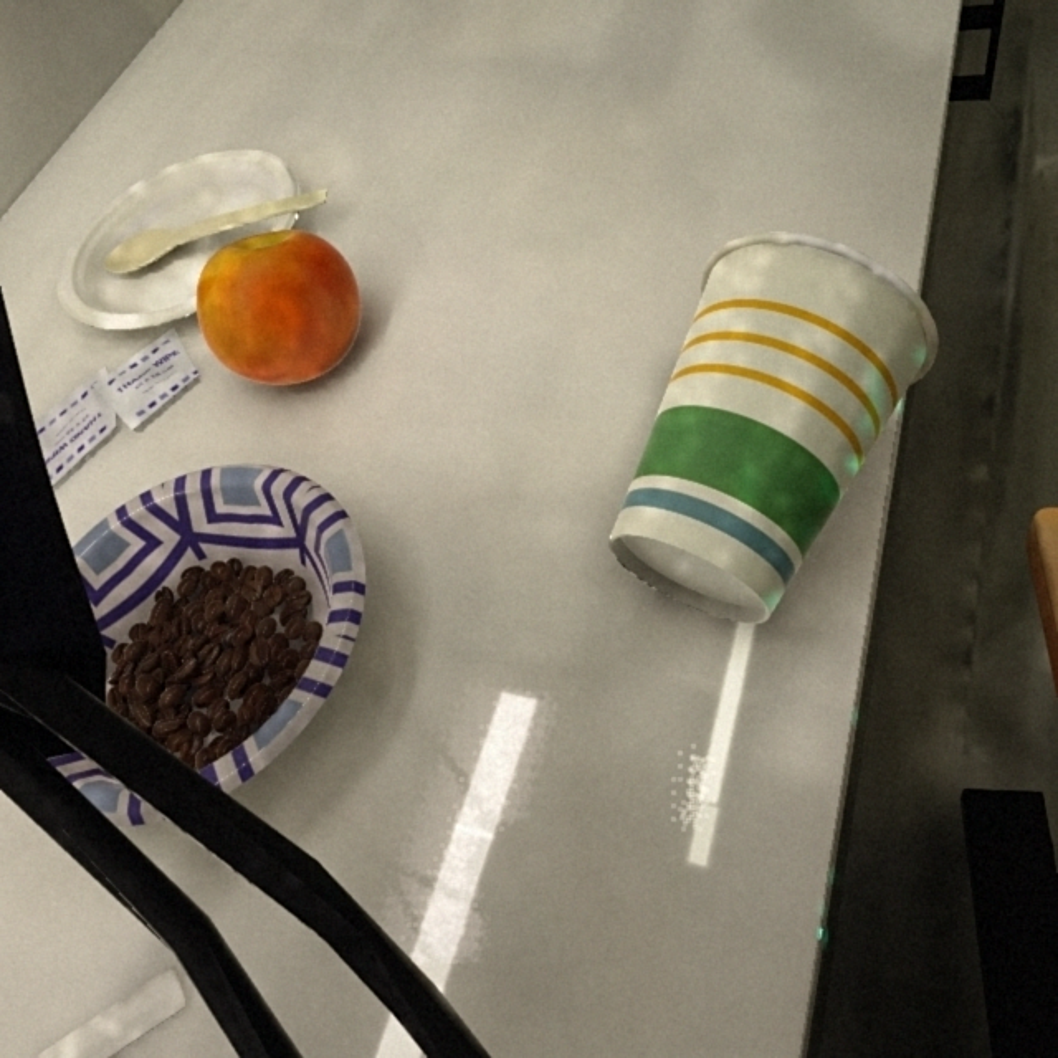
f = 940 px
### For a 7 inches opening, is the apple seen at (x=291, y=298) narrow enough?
Yes.

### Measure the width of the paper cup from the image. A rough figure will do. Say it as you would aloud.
Three inches.

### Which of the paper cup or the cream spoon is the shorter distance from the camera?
The paper cup.

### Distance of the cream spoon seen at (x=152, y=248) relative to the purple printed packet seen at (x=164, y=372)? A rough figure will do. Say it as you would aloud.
Four inches.

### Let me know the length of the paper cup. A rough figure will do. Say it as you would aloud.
Five inches.

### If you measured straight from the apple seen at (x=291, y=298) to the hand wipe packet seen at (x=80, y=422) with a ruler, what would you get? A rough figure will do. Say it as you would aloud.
Six inches.

